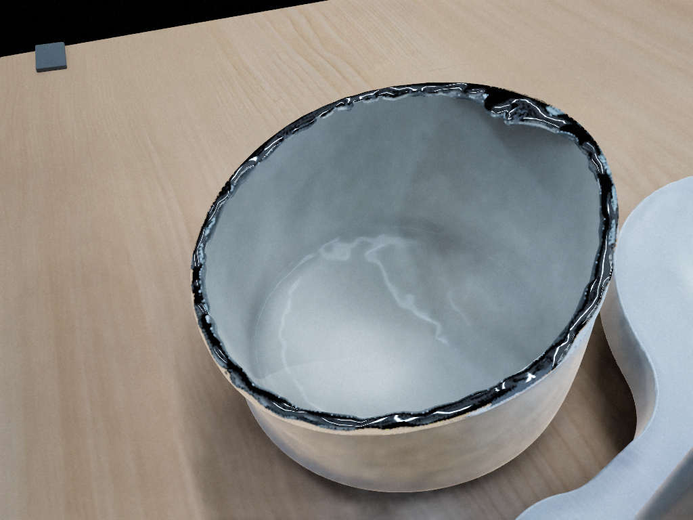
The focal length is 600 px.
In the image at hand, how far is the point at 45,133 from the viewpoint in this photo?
1.171 ft

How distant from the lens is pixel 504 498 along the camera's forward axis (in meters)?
0.194

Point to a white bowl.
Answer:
(344,302)

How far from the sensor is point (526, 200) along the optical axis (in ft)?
0.720

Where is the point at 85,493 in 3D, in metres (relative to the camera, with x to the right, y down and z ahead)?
(-0.086, 0.077, 0.197)

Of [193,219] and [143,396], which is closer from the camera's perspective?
[143,396]

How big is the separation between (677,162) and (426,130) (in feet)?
0.606

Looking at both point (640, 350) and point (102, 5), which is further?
point (102, 5)

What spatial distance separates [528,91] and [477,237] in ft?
0.606

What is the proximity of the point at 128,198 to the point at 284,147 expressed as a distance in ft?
0.420

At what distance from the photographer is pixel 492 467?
0.598 feet

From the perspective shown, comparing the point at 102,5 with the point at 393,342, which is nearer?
the point at 393,342

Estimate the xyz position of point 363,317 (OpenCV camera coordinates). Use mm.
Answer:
(7, 23, 237)

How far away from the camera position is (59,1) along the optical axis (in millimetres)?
1365

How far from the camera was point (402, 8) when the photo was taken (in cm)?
49.1

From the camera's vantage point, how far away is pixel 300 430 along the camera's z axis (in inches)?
5.98

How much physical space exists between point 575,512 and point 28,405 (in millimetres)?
189

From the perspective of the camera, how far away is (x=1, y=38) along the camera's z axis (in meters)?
1.380
